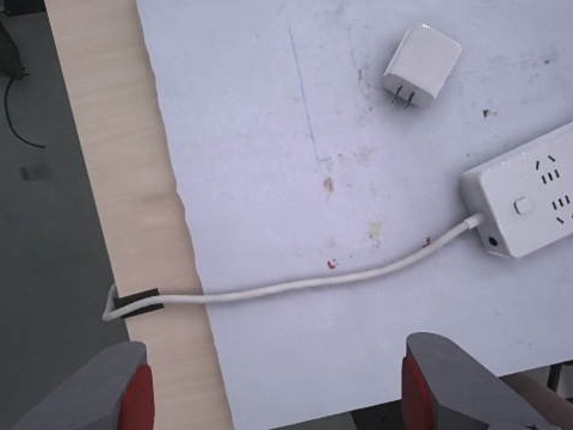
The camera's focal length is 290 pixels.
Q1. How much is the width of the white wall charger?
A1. Looks like 4.9cm.

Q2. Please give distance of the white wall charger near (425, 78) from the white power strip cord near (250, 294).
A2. It's about 24.5cm.

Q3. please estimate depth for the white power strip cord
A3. Roughly 27.2cm.

